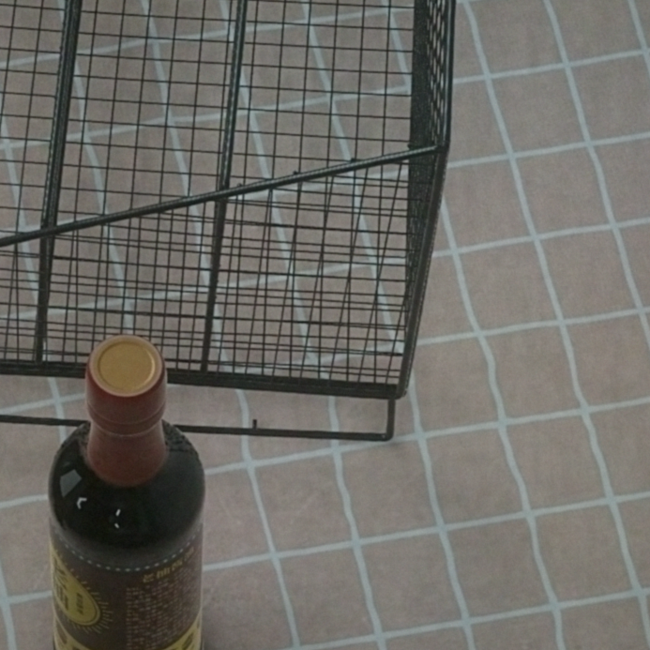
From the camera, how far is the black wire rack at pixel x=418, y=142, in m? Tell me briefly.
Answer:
Around 1.4 m.
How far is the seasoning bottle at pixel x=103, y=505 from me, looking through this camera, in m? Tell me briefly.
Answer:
Roughly 1.2 m.
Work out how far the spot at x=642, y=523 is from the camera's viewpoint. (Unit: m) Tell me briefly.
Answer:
1.4 m, roughly.
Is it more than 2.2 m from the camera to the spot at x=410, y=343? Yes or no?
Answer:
No
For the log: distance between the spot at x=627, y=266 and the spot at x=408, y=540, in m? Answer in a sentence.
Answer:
That's roughly 0.2 m.
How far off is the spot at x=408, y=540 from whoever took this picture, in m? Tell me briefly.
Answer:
Depth: 1.4 m.
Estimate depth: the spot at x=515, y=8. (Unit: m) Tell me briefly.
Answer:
1.6 m or so.
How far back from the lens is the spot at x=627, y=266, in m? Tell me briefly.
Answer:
Depth: 1.5 m.
